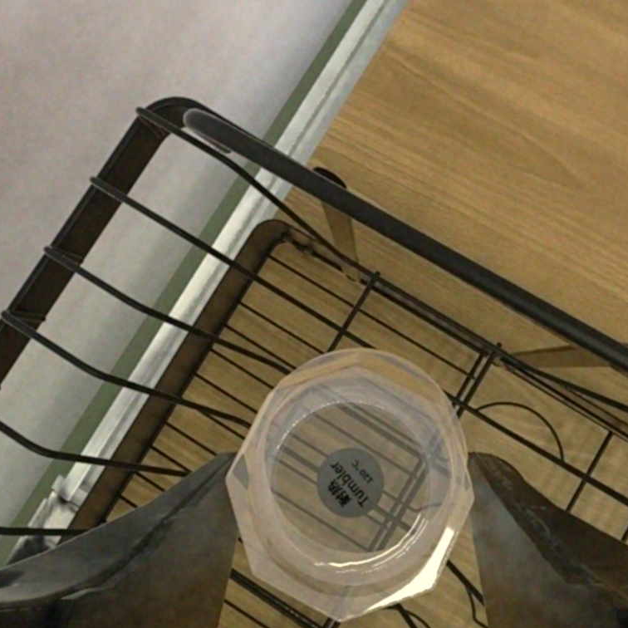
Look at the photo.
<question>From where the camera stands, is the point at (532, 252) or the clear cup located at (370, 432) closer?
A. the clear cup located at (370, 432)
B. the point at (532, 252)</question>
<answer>A.</answer>
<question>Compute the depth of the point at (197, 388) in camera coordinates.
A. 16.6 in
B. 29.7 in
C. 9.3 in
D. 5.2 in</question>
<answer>A.</answer>
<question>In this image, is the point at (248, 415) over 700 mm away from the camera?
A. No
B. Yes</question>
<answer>A.</answer>
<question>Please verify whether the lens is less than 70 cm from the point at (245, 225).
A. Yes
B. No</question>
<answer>A.</answer>
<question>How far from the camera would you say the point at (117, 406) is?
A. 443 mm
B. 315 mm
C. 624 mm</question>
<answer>A.</answer>
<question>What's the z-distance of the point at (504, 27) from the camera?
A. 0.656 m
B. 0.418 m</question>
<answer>B.</answer>
